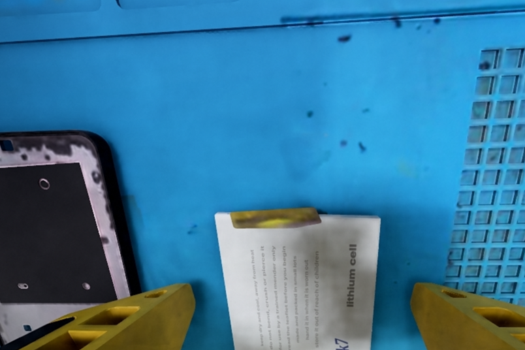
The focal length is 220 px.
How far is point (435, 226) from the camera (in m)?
0.09
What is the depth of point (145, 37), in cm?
7.9
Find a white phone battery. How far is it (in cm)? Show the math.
Position in the image: (294, 347)
Edge pixels: (227, 302), (373, 307)
Size in the image = sqrt((373 - 227)^2 + (307 - 302)^2) = 146 px
Actual size ≈ 6.4 cm
Distance = focal length * actual size / size in the image = 220 * 6.4 / 146 = 9.6 cm
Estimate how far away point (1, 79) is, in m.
0.08
